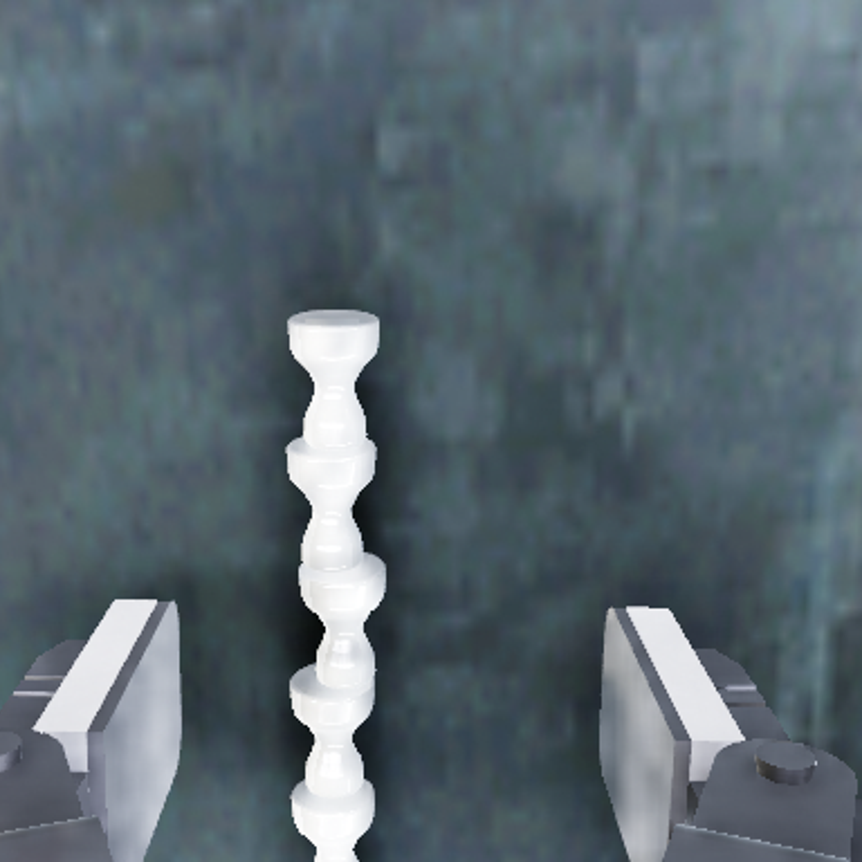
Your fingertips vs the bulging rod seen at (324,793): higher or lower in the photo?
higher
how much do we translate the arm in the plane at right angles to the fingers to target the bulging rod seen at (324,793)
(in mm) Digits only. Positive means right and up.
(-9, -19)
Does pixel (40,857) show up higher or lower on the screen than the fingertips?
lower
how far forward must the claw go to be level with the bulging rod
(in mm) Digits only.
10
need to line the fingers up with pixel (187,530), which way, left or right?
left
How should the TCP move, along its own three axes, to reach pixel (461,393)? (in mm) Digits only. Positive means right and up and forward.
(+9, +33, +17)
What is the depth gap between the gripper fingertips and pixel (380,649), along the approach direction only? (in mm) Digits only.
18
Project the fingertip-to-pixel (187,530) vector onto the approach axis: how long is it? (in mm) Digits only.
18
